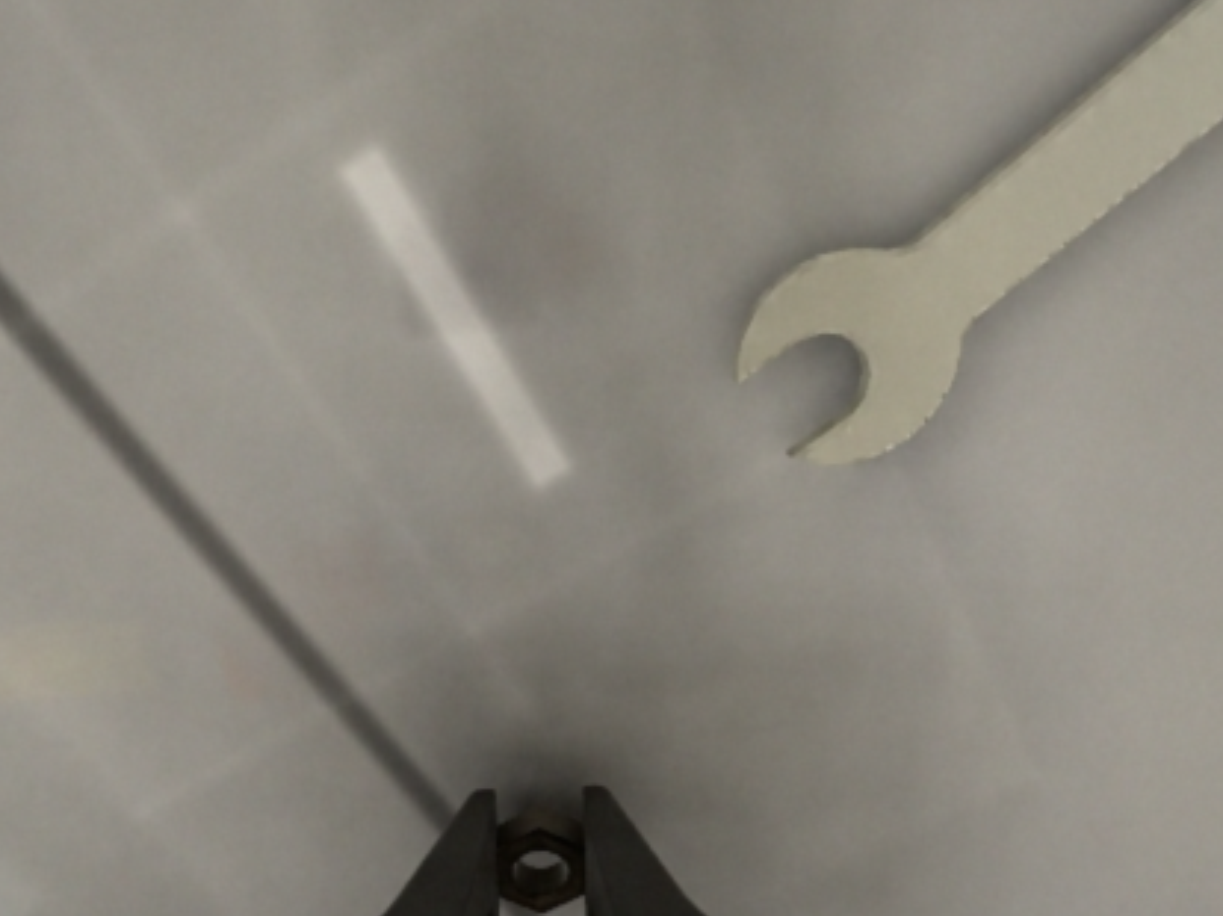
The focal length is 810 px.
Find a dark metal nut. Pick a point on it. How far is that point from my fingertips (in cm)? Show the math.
Where the fingertips would meet: at (540, 823), depth ~ 11.2 cm
Dark metal nut: at (562, 879), depth ~ 10.9 cm
Forward = object depth - fingertip depth = 10.9 - 11.2 = -0.3 cm
Right of the fingertips ~ 0.3 cm
Down from the fingertips ~ 0.7 cm
Straight-line distance = sqrt(forward**2 + right**2 + down**2) = sqrt((-0.3)**2 + 0.3**2 + 0.7**2) = 0.8 cm
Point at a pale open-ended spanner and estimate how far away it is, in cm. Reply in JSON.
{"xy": [1174, 93], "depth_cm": 8.1}
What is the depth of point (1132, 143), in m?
0.08
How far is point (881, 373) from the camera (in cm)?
9.1
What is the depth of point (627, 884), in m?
0.08
